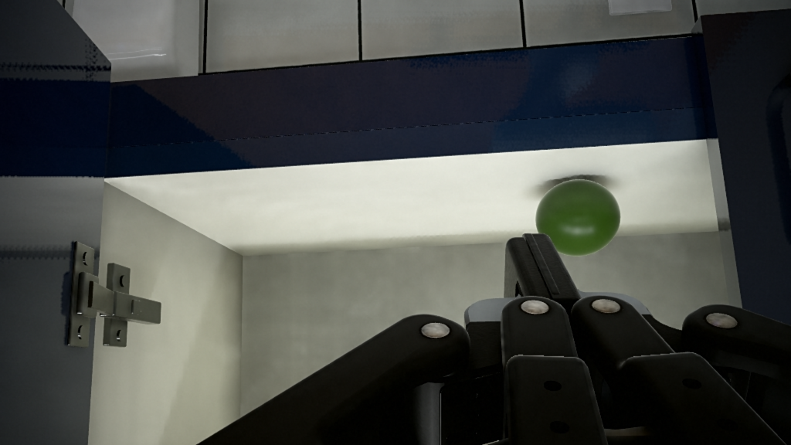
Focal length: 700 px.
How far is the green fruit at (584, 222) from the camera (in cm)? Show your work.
Actual size: about 5.8 cm
Endpoints: (550, 188), (607, 245)
Apparent size = sqrt((607 - 550)^2 + (245 - 188)^2) = 81 px
Distance from the camera = focal length * actual size / apparent size = 700 * 5.8 / 81 = 50.1 cm
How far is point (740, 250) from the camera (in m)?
0.414
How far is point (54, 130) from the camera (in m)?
0.397
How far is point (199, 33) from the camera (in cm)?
89.4
